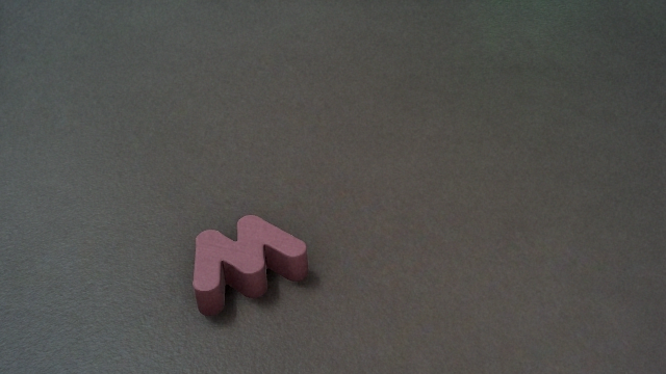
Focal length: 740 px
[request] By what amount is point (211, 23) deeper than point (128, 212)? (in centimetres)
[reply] 10 centimeters
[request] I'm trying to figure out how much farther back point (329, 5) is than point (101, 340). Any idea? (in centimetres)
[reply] 16 centimeters
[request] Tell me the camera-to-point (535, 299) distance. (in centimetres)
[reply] 21 centimeters
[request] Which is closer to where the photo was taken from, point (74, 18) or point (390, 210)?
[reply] point (390, 210)
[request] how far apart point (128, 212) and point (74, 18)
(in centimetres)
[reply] 15 centimeters
